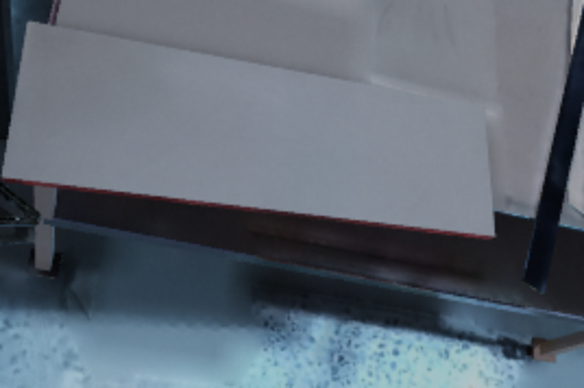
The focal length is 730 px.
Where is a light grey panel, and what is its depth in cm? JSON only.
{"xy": [99, 110], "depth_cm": 83.3}
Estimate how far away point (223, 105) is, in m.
0.884
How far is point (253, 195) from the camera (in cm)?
85.8
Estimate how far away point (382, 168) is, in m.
0.925
